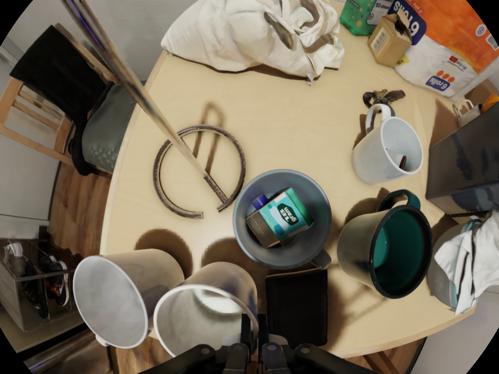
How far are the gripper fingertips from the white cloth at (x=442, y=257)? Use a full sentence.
The Euclidean distance from the gripper fingertips to the white cloth at (x=442, y=257) is 284 millimetres.
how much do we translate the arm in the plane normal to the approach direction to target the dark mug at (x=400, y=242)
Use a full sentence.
Pointing the fingers straight at the dark mug at (x=400, y=242) calls for a shift of 204 millimetres to the right and 36 millimetres up.
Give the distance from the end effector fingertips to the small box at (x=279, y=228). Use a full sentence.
Right now, the small box at (x=279, y=228) is 101 millimetres from the gripper tips.
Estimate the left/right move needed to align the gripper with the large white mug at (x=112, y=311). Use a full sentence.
Measured sideways from the fingers, the position of the large white mug at (x=112, y=311) is 155 millimetres to the left.
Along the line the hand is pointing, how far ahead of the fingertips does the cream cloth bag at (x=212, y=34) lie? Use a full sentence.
Along where the gripper points, the separation between its tips and the cream cloth bag is 72 millimetres.
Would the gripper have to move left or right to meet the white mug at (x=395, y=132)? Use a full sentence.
The side of the gripper that the white mug at (x=395, y=132) is on is the right.
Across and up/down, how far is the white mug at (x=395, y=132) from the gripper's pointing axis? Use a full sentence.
To line the gripper up with the white mug at (x=395, y=132) in its own frame, it should move 201 millimetres to the right and 189 millimetres up.
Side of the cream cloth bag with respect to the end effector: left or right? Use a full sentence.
The lateral correction needed for the cream cloth bag is to the left.
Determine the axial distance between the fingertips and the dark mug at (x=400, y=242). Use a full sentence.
In the pointing direction, the distance still to close between the jaws and the dark mug at (x=400, y=242) is 75 millimetres.
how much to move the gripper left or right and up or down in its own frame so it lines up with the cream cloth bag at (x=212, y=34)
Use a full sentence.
The alignment correction needed for the cream cloth bag at (x=212, y=34) in the tool frame is 57 millimetres to the left and 332 millimetres up.
